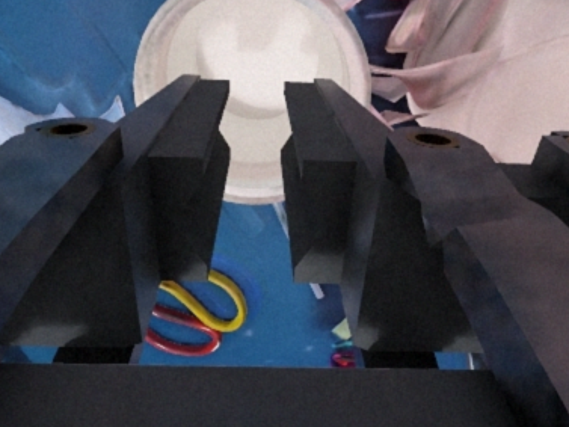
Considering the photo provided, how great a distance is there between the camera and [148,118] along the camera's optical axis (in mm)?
69

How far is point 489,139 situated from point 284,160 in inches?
5.10

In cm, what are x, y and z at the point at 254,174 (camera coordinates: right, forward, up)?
(-1.2, 16.1, 1.5)

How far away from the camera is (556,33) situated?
167 mm

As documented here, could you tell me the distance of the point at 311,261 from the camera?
66 mm

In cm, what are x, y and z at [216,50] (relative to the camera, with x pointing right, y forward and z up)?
(-3.0, 18.4, 7.2)

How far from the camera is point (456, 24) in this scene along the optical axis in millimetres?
238

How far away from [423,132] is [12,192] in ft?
0.143

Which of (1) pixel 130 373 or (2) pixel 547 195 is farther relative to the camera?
(2) pixel 547 195

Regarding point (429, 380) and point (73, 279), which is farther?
point (73, 279)

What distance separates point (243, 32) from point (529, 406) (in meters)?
0.184

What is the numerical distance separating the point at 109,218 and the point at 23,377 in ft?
0.085

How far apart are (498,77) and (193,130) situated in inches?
6.73

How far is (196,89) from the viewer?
9.4 cm

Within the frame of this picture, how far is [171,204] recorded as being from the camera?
60 millimetres

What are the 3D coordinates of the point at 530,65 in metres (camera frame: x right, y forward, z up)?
(0.100, 0.176, 0.061)

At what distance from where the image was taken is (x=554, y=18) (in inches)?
6.57

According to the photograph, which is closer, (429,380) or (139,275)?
(429,380)

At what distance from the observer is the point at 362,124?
7.2 cm

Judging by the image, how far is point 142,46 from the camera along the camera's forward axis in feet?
0.393

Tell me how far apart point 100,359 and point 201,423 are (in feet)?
0.129
